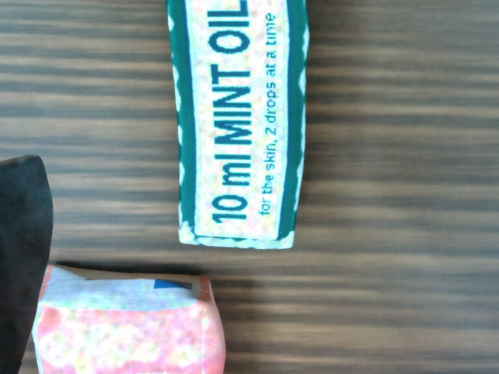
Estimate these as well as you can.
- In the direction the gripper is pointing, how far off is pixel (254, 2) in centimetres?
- About 6.2 cm.
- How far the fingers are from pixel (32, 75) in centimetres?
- About 10.5 cm.
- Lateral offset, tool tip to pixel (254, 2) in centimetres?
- Left: 0.5 cm.
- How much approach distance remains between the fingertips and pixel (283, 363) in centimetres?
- About 8.3 cm.
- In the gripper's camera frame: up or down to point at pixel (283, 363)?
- Down.
